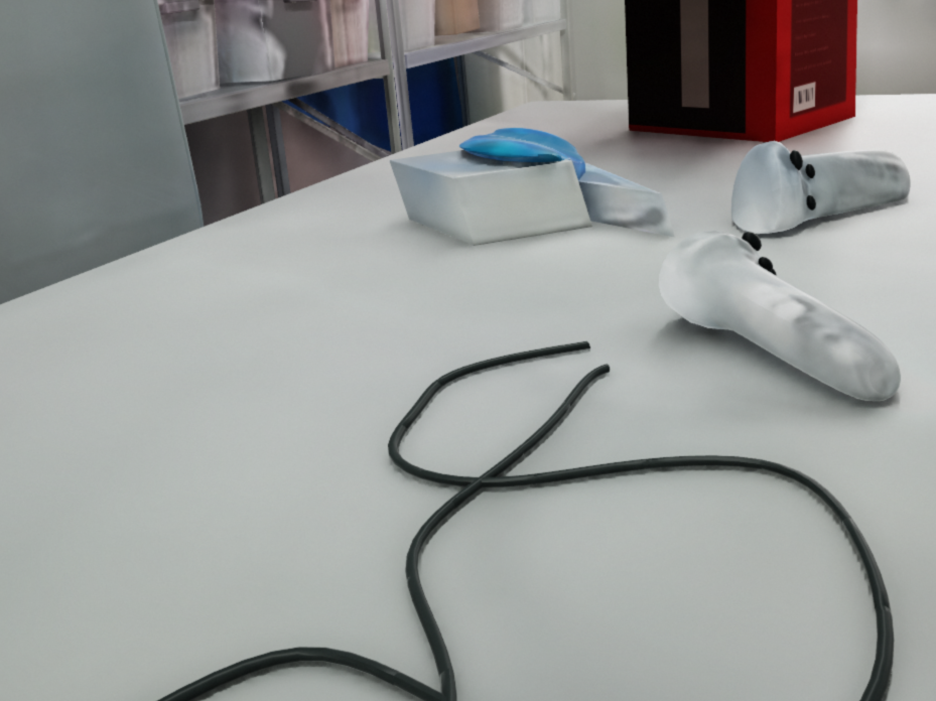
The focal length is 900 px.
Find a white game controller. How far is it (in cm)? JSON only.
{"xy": [784, 327], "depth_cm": 38.3}
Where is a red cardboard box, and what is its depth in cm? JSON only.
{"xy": [706, 15], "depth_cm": 89.8}
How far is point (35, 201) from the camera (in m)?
0.738
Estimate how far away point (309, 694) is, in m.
0.240
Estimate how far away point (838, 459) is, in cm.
32.6
